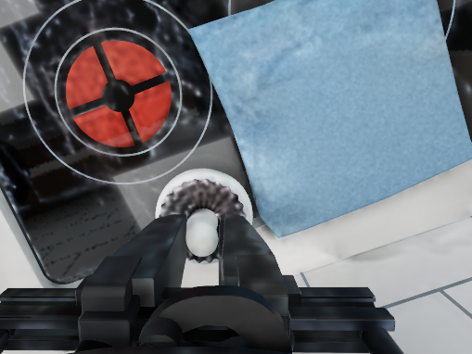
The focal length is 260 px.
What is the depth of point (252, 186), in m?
0.129
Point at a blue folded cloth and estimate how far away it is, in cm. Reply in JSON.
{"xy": [375, 120], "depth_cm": 12.4}
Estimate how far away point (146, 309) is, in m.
0.064
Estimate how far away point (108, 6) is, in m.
0.122
